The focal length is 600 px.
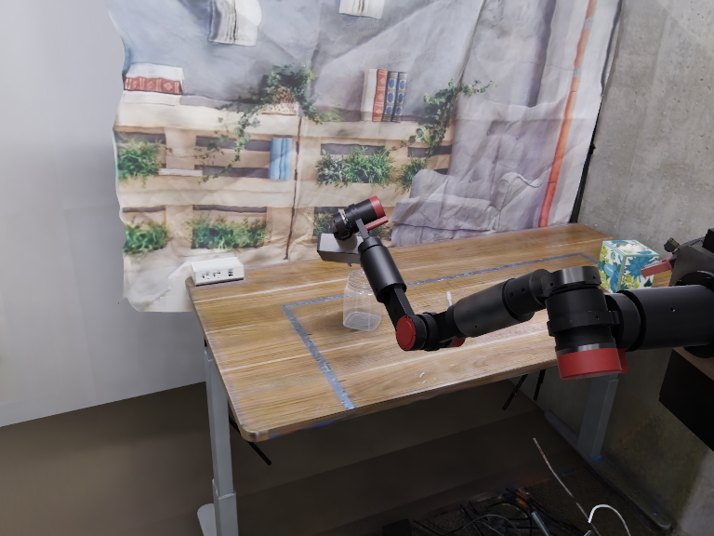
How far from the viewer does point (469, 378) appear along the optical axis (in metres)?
1.315

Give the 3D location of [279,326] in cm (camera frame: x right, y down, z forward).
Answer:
(-19.4, 14.5, 149.5)

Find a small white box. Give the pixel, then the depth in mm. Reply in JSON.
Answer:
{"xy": [230, 272], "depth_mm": 1703}

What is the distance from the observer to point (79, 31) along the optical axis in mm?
2054

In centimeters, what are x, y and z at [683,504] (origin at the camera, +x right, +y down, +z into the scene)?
(109.4, 79.2, 200.5)

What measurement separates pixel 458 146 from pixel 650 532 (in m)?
1.459

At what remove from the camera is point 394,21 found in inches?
66.39

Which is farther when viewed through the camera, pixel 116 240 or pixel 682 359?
pixel 116 240

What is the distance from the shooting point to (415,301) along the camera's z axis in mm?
1641

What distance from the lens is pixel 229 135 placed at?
1612mm

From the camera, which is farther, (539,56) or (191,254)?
(539,56)

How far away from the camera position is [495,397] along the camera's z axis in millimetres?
2704

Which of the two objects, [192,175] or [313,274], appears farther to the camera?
[313,274]

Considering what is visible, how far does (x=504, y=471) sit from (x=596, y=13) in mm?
1651

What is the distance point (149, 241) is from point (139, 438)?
1.100 m

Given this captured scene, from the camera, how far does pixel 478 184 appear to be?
2.031 metres

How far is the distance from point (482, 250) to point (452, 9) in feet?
2.470

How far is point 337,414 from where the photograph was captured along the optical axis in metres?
1.194
